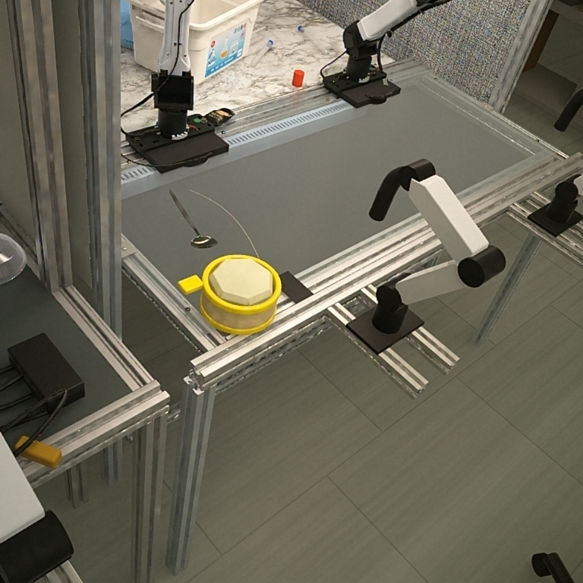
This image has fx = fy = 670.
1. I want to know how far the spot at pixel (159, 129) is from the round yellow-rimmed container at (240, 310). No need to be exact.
0.6 m.
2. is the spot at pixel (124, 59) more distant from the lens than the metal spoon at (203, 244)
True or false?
True.
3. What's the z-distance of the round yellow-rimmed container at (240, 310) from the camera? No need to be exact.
1.1 m.
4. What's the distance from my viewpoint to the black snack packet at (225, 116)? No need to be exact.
1.6 m.
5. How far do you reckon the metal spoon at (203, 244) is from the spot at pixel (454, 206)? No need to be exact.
0.5 m.
